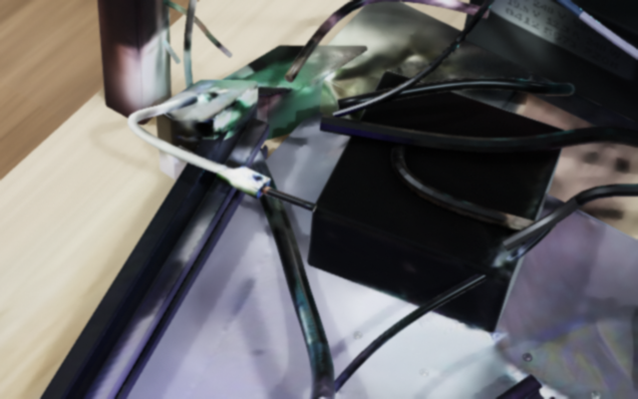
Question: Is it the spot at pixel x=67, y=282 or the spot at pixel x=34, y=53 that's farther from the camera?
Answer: the spot at pixel x=34, y=53

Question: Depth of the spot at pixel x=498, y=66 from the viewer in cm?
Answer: 83.2 cm

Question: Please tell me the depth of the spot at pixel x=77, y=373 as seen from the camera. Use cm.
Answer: 68.1 cm

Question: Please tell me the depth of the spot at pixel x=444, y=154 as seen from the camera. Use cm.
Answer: 75.5 cm

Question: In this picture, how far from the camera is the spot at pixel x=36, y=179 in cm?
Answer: 80.4 cm

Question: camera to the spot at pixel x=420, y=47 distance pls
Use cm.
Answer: 83.8 cm

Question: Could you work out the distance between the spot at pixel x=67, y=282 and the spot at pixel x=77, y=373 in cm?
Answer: 9.0 cm

